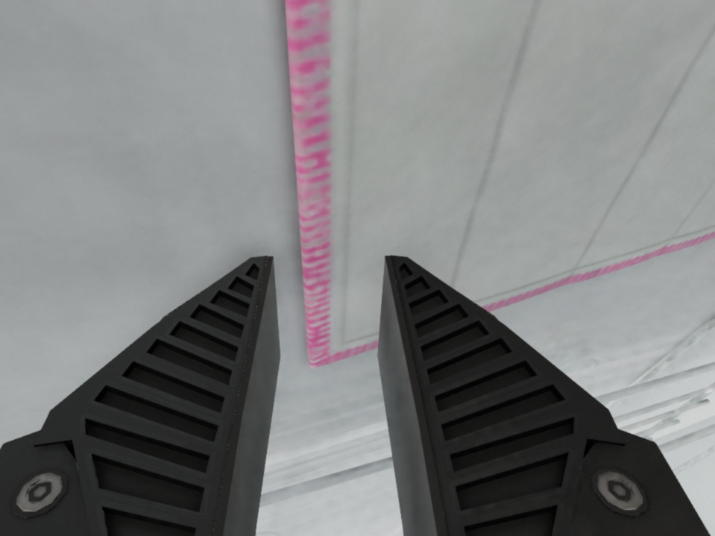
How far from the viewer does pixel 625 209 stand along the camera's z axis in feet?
0.496

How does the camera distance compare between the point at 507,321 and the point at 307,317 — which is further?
the point at 507,321

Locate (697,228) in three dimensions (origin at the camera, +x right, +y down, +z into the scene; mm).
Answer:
(122, -15, 182)

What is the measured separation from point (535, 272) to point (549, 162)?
0.050 metres

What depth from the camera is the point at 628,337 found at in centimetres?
26.0

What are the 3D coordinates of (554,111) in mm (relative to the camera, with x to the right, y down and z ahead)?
(42, -34, 106)

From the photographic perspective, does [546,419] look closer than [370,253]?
Yes

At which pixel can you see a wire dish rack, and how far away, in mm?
(638,385), 243 mm

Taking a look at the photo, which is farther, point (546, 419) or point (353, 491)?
point (353, 491)

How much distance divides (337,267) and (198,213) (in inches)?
1.47

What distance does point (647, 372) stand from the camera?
0.328m

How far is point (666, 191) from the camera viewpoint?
0.152 m

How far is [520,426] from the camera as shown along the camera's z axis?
0.064 m

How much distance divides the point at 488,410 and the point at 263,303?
39 millimetres

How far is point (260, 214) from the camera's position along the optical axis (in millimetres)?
99

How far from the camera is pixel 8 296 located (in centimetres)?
8.9

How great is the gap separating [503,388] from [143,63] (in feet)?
0.229

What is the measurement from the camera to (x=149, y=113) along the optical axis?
0.074 m
